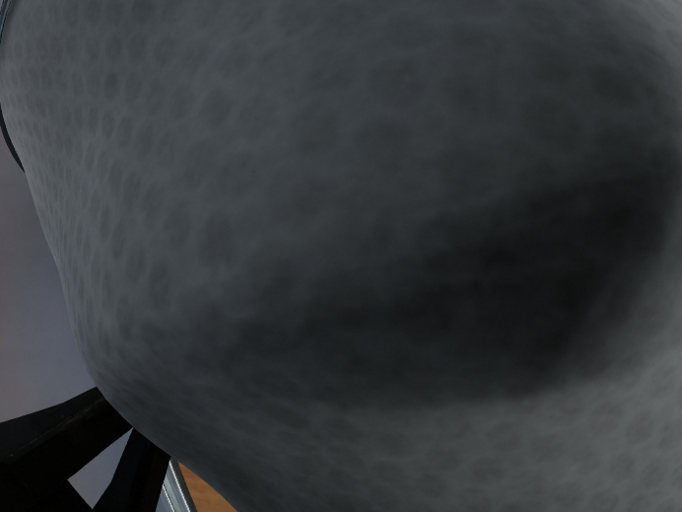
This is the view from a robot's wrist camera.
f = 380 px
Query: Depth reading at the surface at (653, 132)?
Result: Approx. 1.7 centimeters
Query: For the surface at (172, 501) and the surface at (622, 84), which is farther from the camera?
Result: The surface at (172, 501)
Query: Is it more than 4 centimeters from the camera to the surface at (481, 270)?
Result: No
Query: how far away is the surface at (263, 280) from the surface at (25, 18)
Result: Approx. 5.4 centimeters
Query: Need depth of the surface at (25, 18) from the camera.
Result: Approx. 3.2 centimeters
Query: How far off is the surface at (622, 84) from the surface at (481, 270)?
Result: Approx. 1.5 centimeters
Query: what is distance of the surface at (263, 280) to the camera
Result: Approx. 2.1 centimeters
